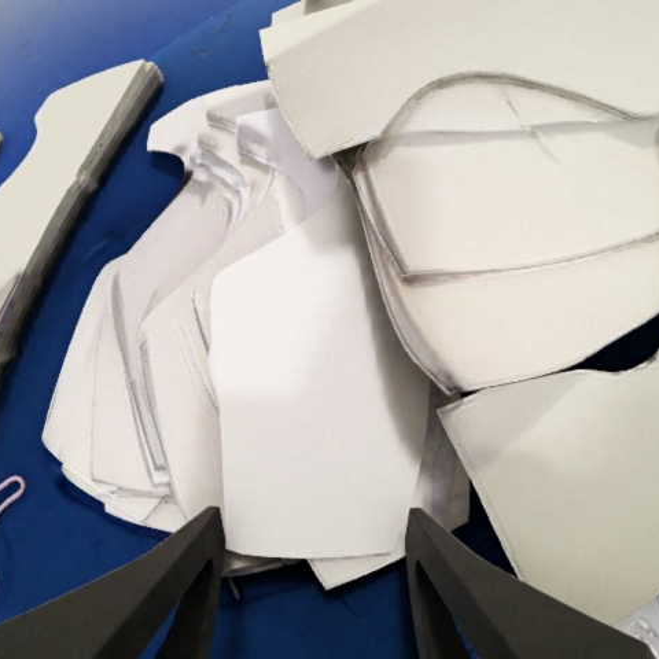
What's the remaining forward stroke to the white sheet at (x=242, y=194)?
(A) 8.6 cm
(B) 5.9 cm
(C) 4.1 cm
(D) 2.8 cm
A
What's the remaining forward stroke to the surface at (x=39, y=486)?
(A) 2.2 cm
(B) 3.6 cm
B
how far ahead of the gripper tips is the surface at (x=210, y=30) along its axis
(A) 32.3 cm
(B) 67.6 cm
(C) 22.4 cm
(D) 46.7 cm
C
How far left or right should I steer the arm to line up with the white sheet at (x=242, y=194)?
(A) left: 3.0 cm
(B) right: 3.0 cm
A
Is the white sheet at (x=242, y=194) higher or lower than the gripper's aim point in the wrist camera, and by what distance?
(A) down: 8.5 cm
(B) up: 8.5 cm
B
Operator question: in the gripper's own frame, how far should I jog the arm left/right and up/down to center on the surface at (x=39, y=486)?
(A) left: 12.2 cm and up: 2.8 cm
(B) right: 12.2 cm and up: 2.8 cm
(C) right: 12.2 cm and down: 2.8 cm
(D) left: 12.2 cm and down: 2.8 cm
D
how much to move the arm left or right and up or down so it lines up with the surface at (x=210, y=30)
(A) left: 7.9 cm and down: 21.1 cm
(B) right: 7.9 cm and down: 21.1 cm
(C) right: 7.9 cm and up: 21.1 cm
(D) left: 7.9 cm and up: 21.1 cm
D
